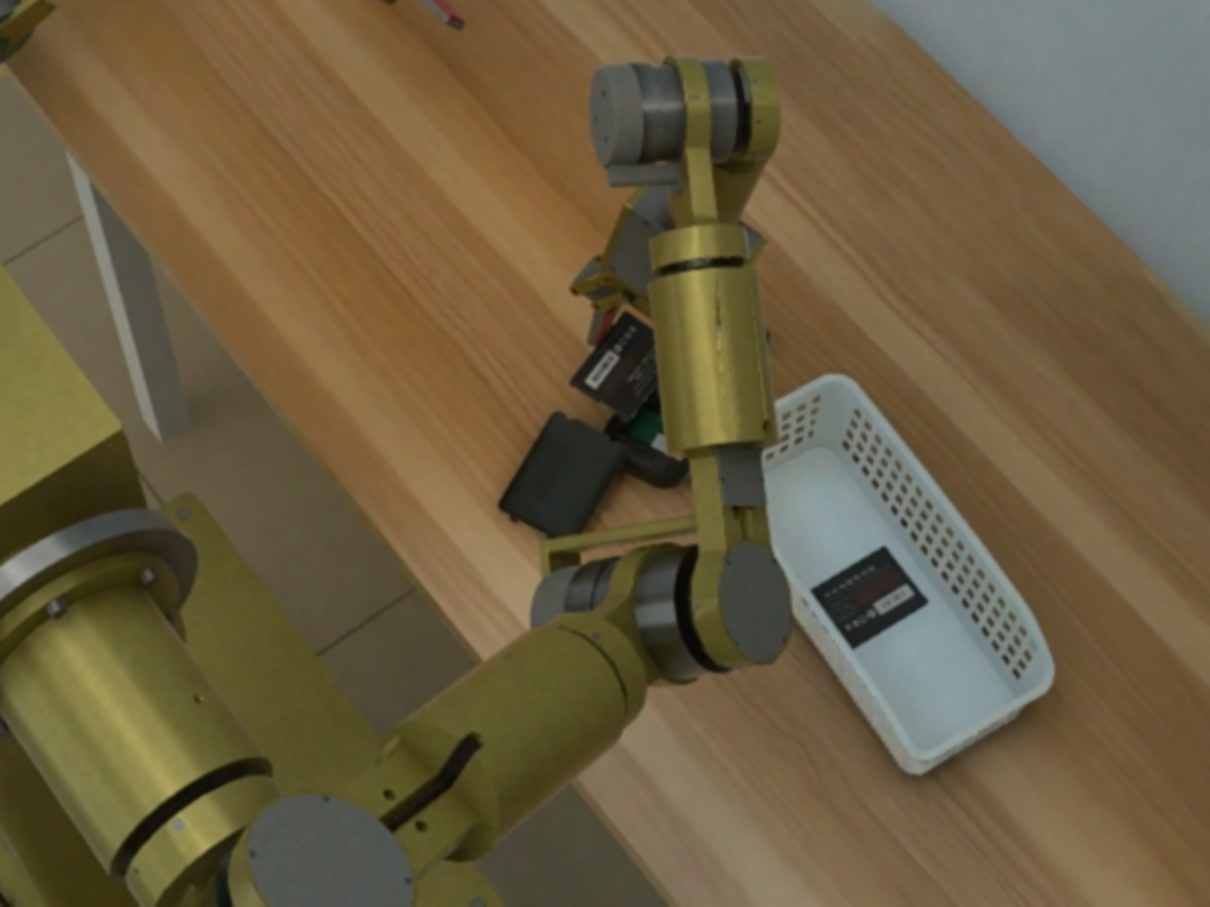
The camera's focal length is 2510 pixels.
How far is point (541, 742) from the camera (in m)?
1.339
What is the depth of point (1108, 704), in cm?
174.8
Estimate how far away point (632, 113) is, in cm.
147.8
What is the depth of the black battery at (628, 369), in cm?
186.5
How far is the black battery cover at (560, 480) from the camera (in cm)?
184.5
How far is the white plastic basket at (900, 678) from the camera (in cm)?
185.6
